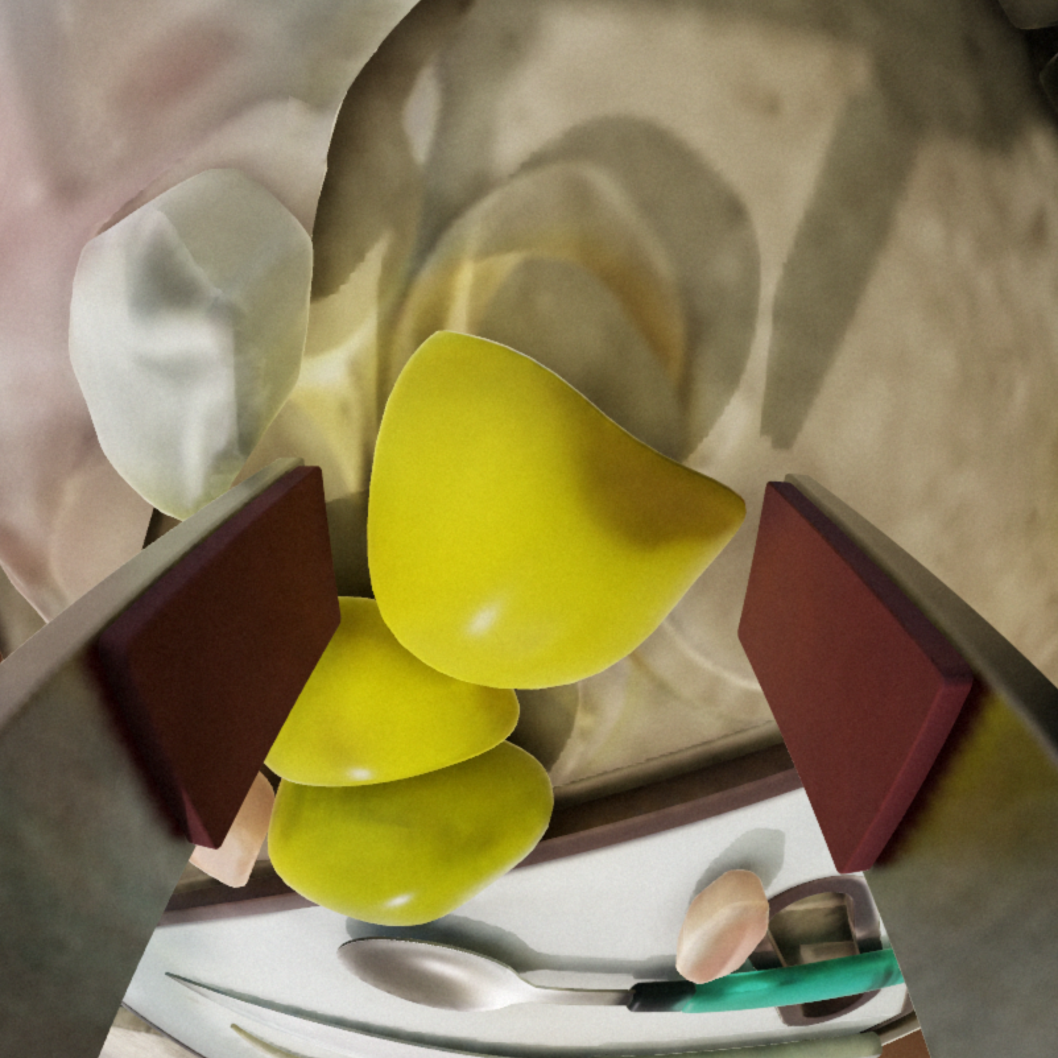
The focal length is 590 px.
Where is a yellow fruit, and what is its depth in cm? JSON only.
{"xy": [476, 503], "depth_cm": 5.6}
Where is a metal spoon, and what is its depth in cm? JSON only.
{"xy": [385, 966], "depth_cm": 13.5}
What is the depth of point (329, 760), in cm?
8.8
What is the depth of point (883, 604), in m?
0.04
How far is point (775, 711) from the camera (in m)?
0.06
